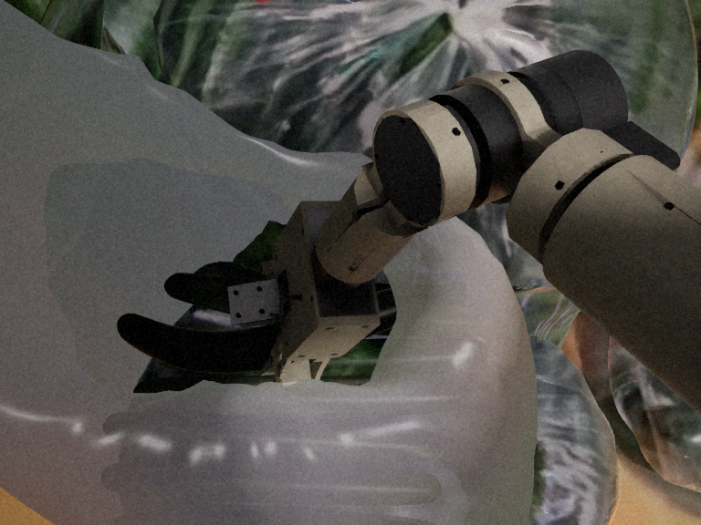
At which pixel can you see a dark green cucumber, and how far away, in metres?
(195,350), 0.662 metres

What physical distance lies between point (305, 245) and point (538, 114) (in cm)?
17.6

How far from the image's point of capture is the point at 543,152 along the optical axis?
353 mm

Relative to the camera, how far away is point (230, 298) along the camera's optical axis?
55.6 centimetres

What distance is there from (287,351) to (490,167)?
22.4 cm

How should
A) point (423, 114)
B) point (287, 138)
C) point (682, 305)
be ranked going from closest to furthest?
point (682, 305) → point (423, 114) → point (287, 138)

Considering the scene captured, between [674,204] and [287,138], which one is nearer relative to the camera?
[674,204]

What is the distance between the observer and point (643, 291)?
0.311 meters

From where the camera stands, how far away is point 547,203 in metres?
0.346

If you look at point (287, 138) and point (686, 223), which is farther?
point (287, 138)

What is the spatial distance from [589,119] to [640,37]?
38.8 cm

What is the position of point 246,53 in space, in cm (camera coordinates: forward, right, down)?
(70.8, -8.9, -17.9)

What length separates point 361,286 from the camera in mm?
499

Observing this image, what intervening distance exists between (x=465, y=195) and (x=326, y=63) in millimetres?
358

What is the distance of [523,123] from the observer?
14.72 inches

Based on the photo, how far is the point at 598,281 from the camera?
0.326 m

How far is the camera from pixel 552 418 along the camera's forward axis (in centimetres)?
79.8

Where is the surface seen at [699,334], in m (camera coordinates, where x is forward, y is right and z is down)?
(0.296, 0.125, 0.026)
